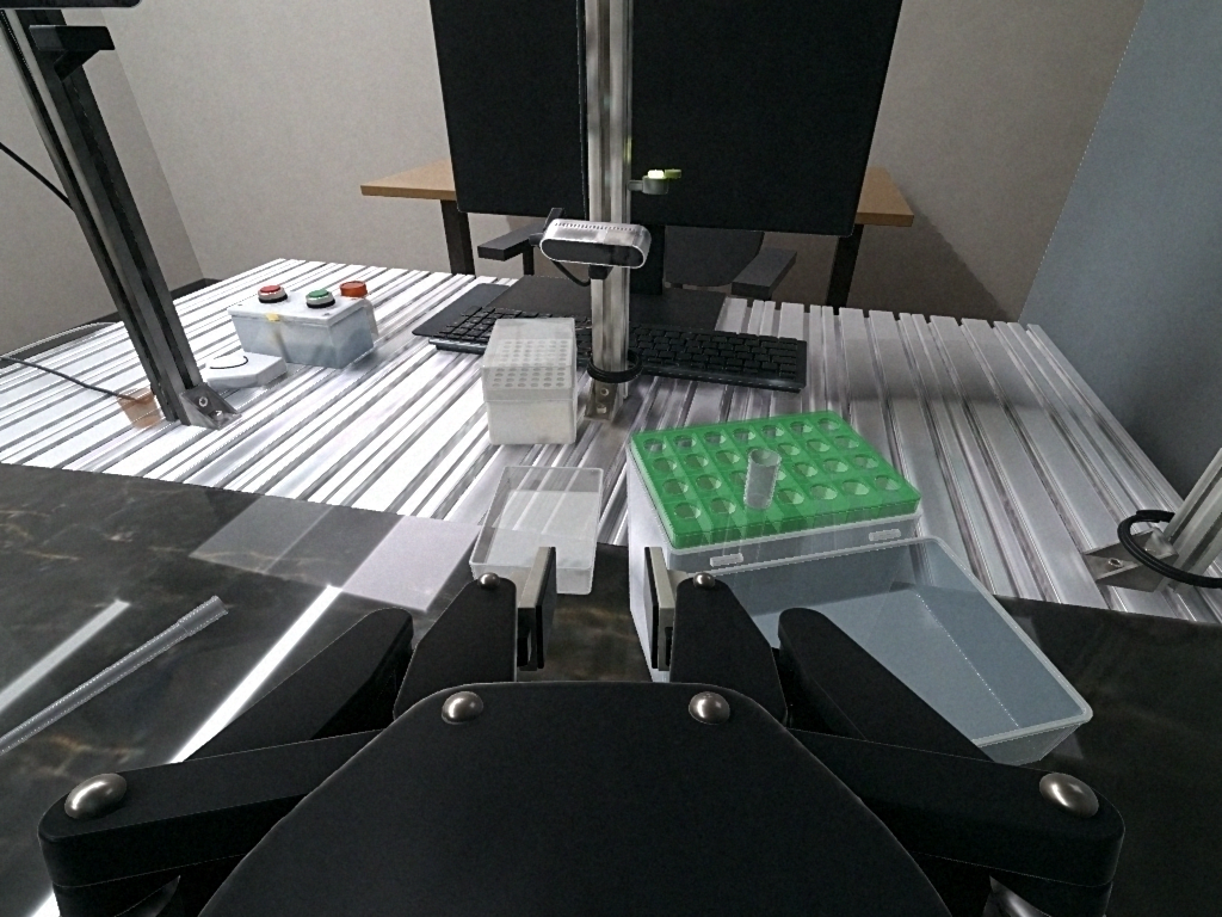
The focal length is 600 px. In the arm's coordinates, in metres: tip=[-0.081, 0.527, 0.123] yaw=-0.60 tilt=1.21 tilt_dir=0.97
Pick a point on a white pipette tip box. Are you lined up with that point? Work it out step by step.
White pipette tip box: pixel (532, 361)
Spot straight below the gripper: (605, 852)
Gap right in the picture ≈ -0.066 m
Gap up in the picture ≈ 0.356 m
Picture right, in the arm's axes = (cos(yaw), sin(yaw)) = (cos(-0.60), sin(-0.60)) = (0.825, -0.565)
Picture up, in the arm's axes = (-sin(yaw), cos(yaw)) = (0.565, 0.825)
Move = gap right × picture right + gap up × picture up = -0.066 × (0.825, -0.565) + 0.356 × (0.565, 0.825) = (0.147, 0.331) m
New position = tip + move = (-0.081, 0.527) + (0.147, 0.331) = (0.066, 0.858) m
Distance to move = √(0.147² + 0.331²) = 0.362 m
Lined up (within 0.02 m)? 0.362 ≥ 0.02, so no
